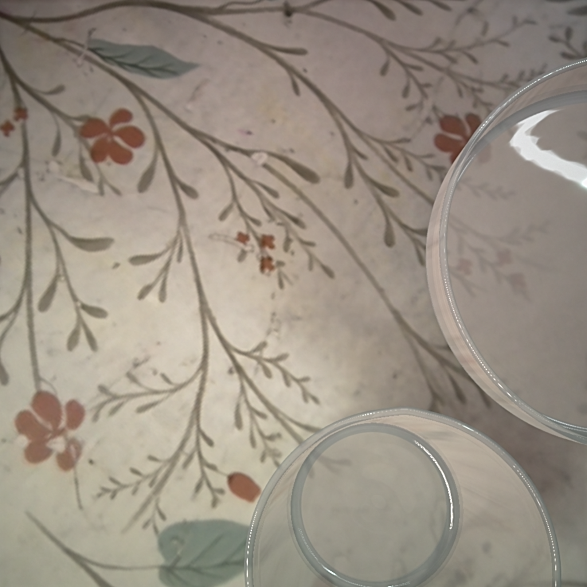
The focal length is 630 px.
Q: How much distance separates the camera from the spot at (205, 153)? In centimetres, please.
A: ~16.3cm
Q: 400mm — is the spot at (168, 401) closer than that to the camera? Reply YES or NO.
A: YES
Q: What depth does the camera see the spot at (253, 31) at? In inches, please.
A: ~6.5in
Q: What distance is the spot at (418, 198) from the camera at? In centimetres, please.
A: ~16.0cm
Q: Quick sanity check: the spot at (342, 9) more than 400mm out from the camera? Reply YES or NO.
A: NO
